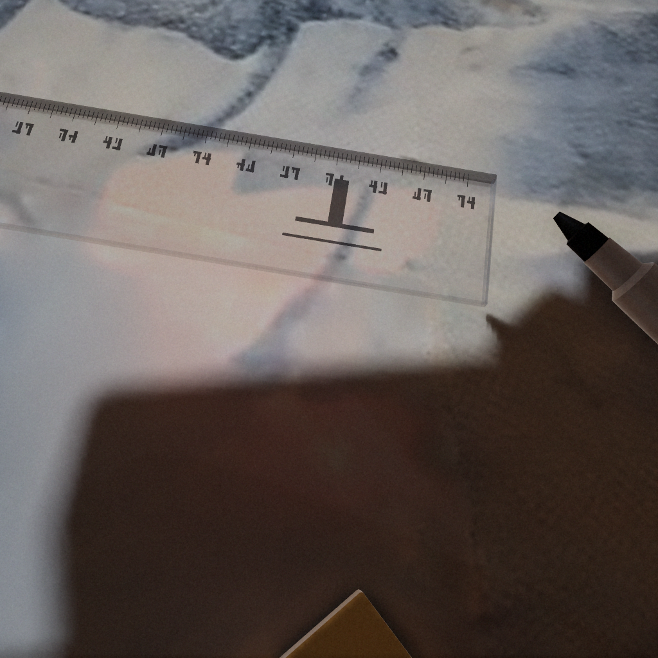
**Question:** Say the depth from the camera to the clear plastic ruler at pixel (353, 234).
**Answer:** Approximately 12.3cm.

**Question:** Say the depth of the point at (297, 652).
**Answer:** Approximately 9.7cm.

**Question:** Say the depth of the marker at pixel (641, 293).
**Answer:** Approximately 8.8cm.

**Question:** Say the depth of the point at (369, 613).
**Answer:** Approximately 10.0cm.

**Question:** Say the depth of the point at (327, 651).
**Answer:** Approximately 9.7cm.

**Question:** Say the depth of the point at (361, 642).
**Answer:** Approximately 9.8cm.

